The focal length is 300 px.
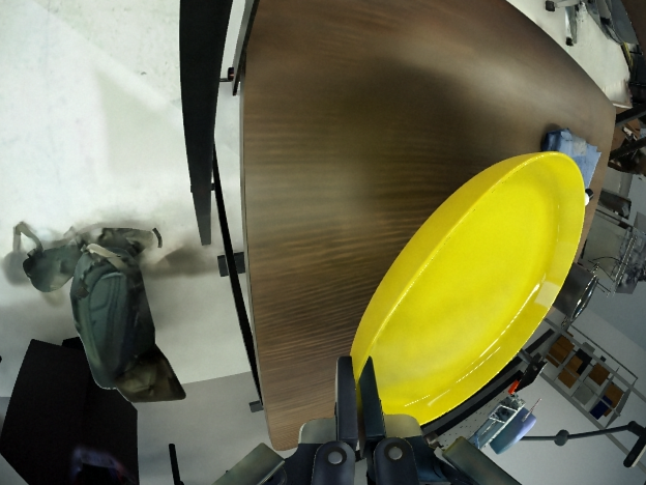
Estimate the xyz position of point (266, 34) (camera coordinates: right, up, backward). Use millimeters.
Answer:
(-26, 96, -112)

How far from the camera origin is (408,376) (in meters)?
0.16

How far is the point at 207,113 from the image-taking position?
0.23 meters

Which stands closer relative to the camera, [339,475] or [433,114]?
[339,475]

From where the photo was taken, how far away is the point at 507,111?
193mm

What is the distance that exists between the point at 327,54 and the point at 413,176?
93 mm

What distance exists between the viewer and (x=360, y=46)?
0.13m

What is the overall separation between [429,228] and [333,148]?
0.08 m

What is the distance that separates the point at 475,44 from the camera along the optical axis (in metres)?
0.15

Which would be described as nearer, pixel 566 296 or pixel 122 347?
pixel 566 296

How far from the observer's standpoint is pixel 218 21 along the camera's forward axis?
0.13 metres

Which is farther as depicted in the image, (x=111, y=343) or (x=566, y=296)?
(x=111, y=343)

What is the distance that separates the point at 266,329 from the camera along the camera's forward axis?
18.6cm

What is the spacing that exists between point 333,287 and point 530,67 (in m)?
0.26

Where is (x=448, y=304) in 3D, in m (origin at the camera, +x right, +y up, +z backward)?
(0.061, -0.030, -0.133)

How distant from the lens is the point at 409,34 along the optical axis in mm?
137

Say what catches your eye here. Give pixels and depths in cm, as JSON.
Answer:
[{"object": "yellow plate", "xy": [456, 341], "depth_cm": 15.8}, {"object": "metal pot", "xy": [577, 290], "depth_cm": 35.4}]

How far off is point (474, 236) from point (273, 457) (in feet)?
0.37
